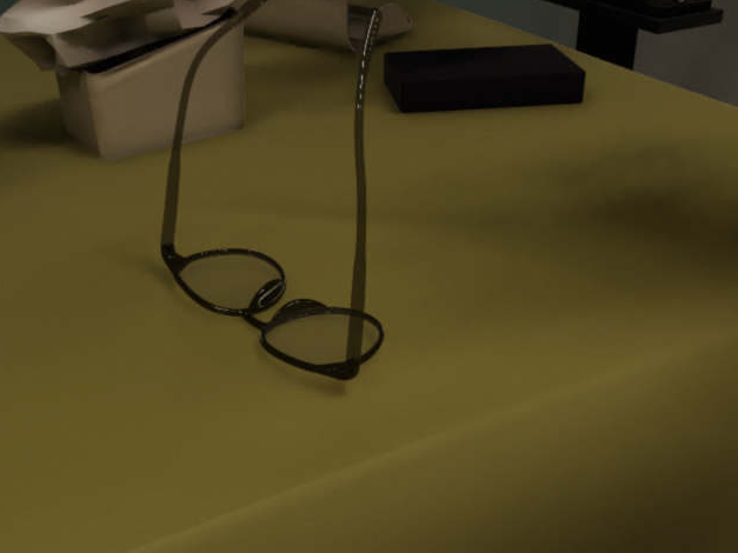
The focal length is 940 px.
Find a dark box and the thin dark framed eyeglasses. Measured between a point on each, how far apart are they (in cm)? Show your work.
Dark box: pixel (476, 72), depth ≈ 71.0 cm
Thin dark framed eyeglasses: pixel (340, 332), depth ≈ 43.4 cm
Offset across the image ≈ 20.0 cm
Depth offset = 71.0 − 43.4 = 27.6 cm
Total distance = √(offset across the image² + depth offset²) = √(20.0² + 27.6²) = 34.1 cm
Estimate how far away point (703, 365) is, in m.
0.426
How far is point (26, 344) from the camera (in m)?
0.442
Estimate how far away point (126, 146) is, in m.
0.646
